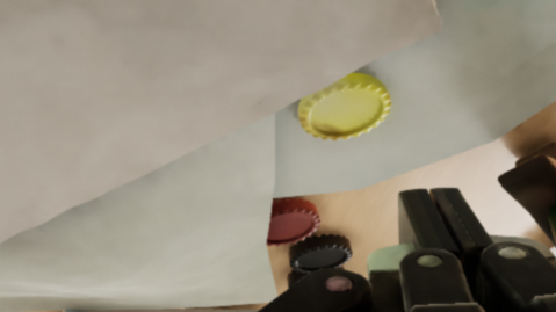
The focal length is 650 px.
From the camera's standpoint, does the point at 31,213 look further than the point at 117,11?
Yes

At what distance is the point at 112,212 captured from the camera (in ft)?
0.774

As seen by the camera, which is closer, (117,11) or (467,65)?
(117,11)

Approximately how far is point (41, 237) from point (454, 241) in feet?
0.521

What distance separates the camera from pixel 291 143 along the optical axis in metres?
0.237

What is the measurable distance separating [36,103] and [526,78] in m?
0.158

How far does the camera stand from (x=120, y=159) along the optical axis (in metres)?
0.188

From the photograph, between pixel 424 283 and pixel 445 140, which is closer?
pixel 424 283

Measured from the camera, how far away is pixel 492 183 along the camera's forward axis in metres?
0.296

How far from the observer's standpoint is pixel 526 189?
238 mm

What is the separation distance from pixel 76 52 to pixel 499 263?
10.4 centimetres

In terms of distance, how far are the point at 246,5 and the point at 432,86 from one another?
3.66 inches

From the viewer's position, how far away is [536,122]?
0.843 feet

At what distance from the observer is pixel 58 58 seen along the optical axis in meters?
0.154

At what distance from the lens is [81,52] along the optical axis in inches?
6.05

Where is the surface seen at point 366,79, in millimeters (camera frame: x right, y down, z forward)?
(29, -25, 212)

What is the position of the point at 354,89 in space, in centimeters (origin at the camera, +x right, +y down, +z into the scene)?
(2.5, -2.2, 21.5)
